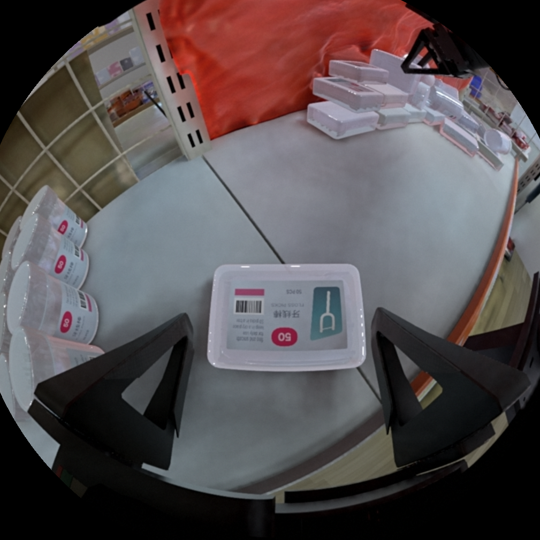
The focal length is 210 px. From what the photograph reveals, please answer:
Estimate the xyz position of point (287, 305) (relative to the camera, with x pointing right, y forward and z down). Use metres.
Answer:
(0.009, 0.102, 0.018)

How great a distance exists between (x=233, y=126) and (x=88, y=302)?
238 millimetres

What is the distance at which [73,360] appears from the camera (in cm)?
7.9

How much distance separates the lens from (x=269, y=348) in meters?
0.094

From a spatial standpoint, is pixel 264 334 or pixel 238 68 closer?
pixel 264 334

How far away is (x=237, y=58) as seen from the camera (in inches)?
4.47

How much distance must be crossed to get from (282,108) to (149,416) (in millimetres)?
318

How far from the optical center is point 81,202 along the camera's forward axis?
167 millimetres

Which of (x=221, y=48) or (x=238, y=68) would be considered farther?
(x=238, y=68)

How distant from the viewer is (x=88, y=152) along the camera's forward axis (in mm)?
133

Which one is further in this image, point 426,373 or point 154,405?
point 426,373

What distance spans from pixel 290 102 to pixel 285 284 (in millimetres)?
248

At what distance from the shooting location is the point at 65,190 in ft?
0.462

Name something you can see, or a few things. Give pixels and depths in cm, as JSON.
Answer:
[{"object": "wire mesh", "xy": [71, 196], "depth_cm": 14.2}, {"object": "plastic box", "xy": [296, 335], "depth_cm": 9.6}, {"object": "tub", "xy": [40, 246], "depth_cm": 8.7}]

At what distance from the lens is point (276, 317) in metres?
0.100

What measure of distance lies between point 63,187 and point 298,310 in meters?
0.280

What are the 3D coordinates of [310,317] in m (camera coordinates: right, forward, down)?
(0.020, 0.099, 0.023)

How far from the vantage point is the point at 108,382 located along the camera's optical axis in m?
0.042
